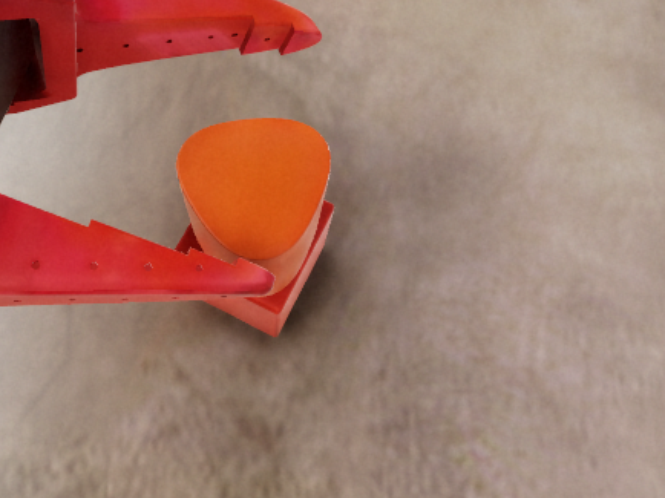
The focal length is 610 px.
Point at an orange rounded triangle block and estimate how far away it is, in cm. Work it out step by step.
Position in the image: (227, 181)
Opposite edges: (179, 183), (320, 217)
Apparent size = sqrt((320 - 179)^2 + (217 - 183)^2) = 145 px
True size: about 3.5 cm
Depth = focal length * true size / apparent size = 610 * 3.5 / 145 = 14.7 cm
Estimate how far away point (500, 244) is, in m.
0.221
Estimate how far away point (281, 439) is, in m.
0.195
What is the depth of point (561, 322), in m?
0.211
